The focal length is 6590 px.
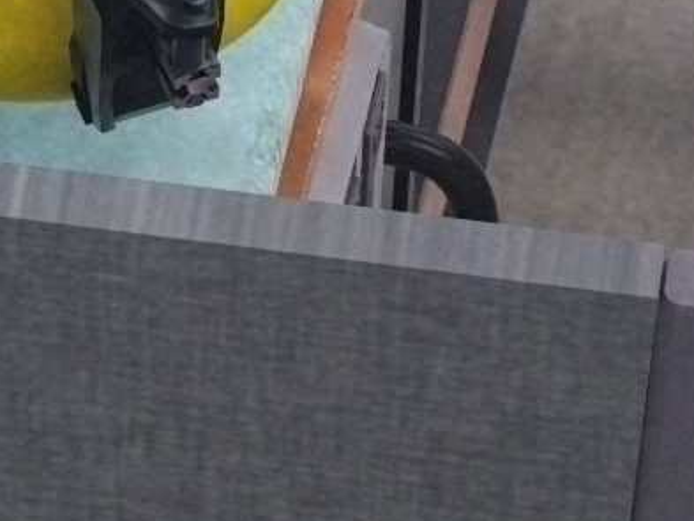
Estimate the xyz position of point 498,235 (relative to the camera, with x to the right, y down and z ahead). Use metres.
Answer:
(0.027, -0.004, 1.161)

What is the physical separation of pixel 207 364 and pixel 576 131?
0.89 meters

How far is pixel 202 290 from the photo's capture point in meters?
1.17

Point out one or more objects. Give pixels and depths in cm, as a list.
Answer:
- yellow banana [13, 45]: 132.4 cm

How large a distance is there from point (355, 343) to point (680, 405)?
0.06m

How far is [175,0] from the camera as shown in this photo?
1.27 m

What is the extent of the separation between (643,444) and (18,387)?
114 mm

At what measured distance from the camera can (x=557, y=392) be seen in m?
1.18

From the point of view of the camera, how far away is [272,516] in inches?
48.15

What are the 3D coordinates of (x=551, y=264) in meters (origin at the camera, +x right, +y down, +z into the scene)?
(0.036, 0.001, 1.158)

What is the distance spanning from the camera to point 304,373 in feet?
3.89

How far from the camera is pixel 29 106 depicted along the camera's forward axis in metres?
1.38

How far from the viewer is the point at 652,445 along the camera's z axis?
118.9 cm

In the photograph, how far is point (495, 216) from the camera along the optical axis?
1722 mm
